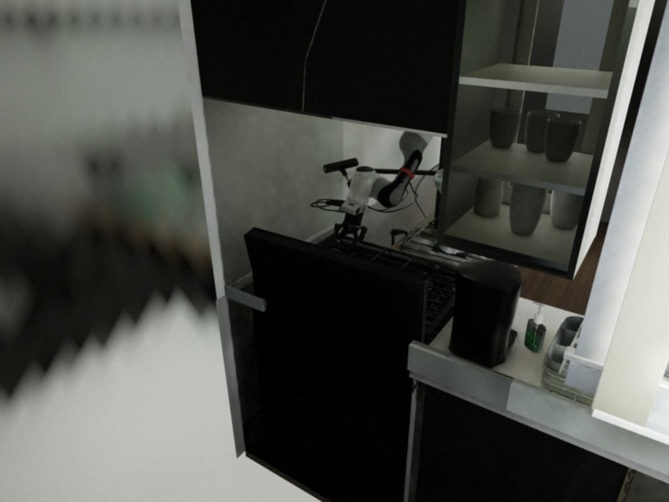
**Question:** How far from the camera would you say the stove grate at <446, 306> is? Tell me briefly.
**Answer:** Estimated at 6 ft.

**Question:** Next, the distance between the jar at <488, 204> and the dish rack utensil caddy at <573, 328>. Tell me briefly.
**Answer:** I'd say 2 ft.

**Question:** Is the jar at <488, 204> more distant from the camera than 3 ft? Write 1 for yes and 0 for no.
**Answer:** 1

**Question:** How far apart, point to point, are the stove grate at <446, 306> and the black coffee maker at <475, 315>? Tell me briefly.
**Answer:** About 1 ft.

